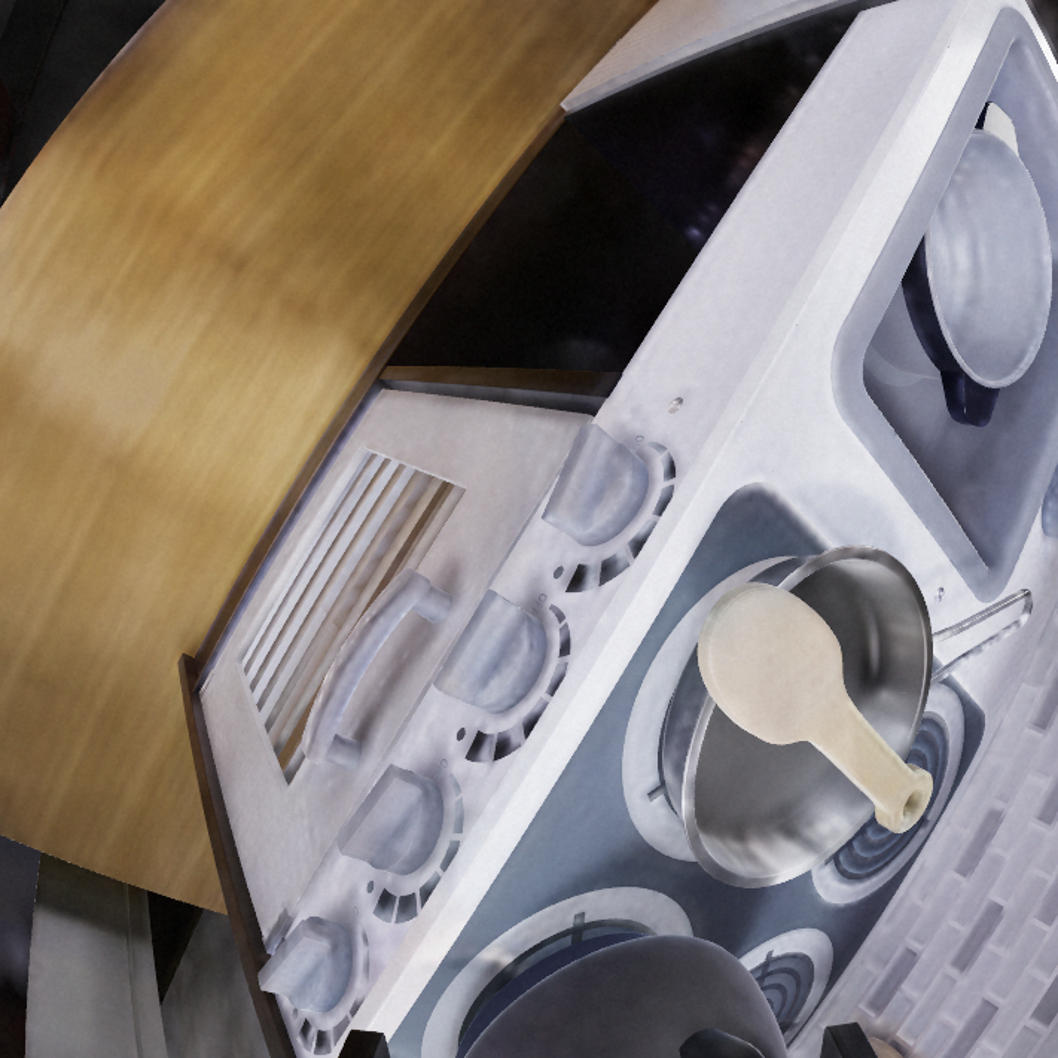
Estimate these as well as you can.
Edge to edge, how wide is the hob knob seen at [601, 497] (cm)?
I'd estimate 3 cm.

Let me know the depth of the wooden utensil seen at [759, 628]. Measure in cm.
I'd estimate 20 cm.

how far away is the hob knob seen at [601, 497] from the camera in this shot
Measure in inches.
10 in or so.

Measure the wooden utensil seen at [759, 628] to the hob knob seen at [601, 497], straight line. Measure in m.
Roughly 0.09 m in a straight line.

